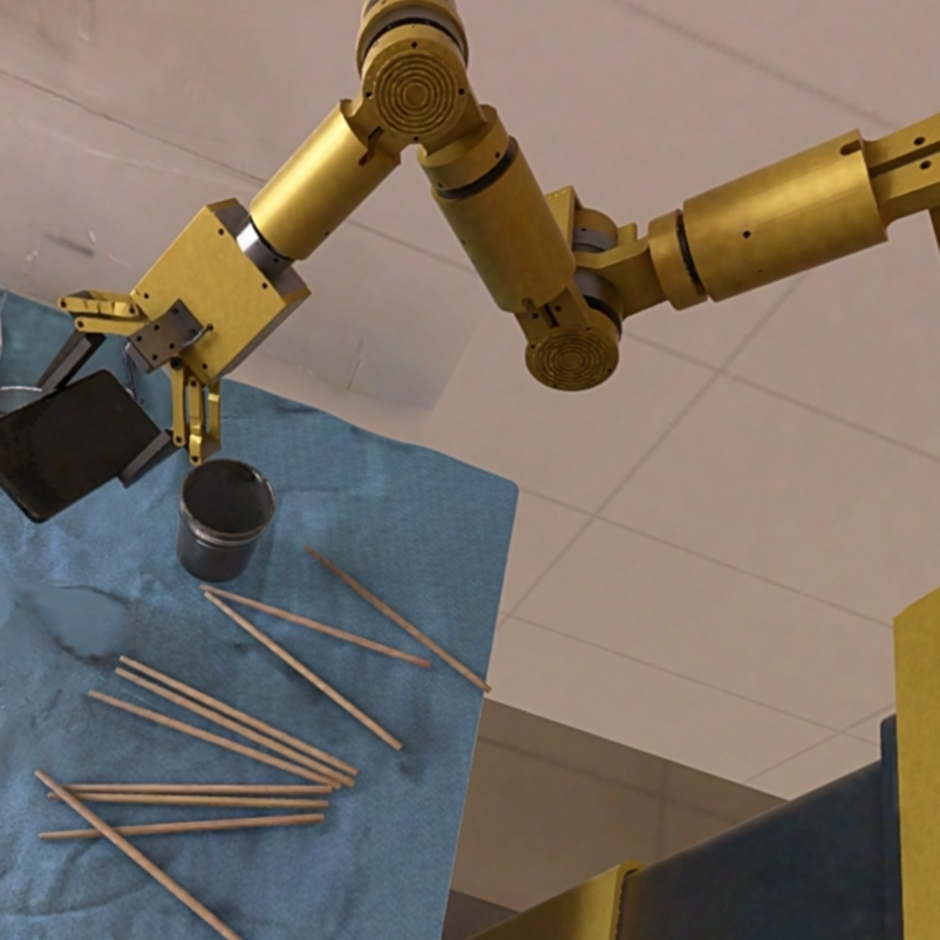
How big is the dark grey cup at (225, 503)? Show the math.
True size ≈ 12.0 cm
Endpoints: (190, 575), (245, 463)
Size in pixels = √((245 − 190)² + (575 − 463)²) = 125 px
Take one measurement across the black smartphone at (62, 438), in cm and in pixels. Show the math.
True size ≈ 8.4 cm
Endpoints: (37, 398), (96, 491)
Size in pixels = √((96 − 37)² + (491 − 398)²) = 110 px
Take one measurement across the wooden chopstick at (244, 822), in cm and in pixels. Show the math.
True size ≈ 17.4 cm
Endpoints: (115, 831), (324, 817)
Size in pixels = √((324 − 115)² + (831 − 817)²) = 209 px
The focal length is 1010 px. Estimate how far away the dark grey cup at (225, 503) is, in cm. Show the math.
Depth = focal length × true size / size in pixels = 1010 × 12.0 / 125 = 97.0 cm
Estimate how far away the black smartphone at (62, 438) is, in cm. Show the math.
Depth = focal length × true size / size in pixels = 1010 × 8.4 / 110 = 77.1 cm
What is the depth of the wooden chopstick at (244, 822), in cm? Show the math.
Depth = focal length × true size / size in pixels = 1010 × 17.4 / 209 = 84.1 cm
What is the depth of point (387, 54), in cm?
57.5
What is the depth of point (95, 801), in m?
0.83
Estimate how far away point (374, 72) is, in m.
0.58
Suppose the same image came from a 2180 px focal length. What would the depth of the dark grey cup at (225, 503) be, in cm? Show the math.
Depth = focal length × true size / size in pixels = 2180 × 12.0 / 125 = 209.3 cm
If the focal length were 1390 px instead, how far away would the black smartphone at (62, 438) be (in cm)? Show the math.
Depth = focal length × true size / size in pixels = 1390 × 8.4 / 110 = 106.1 cm
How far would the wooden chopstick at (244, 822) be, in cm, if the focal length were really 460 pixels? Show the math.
Depth = focal length × true size / size in pixels = 460 × 17.4 / 209 = 38.3 cm
